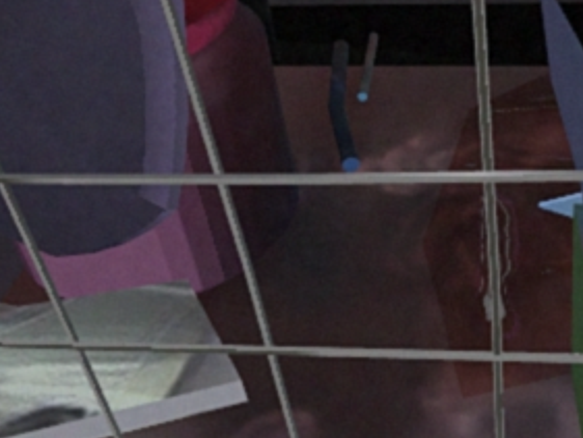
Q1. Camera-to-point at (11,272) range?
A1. Roughly 52.5 centimeters.

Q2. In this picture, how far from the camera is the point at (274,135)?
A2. Roughly 48.7 centimeters.

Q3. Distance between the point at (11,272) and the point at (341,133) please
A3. Roughly 19.2 centimeters.

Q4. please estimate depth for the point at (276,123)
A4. Roughly 49.0 centimeters.

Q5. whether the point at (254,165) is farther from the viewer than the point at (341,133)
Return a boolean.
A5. False

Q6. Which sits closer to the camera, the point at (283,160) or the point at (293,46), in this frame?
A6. The point at (283,160).

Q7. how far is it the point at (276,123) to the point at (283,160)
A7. Roughly 2.1 centimeters.

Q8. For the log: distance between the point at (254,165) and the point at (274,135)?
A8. Roughly 2.3 centimeters.

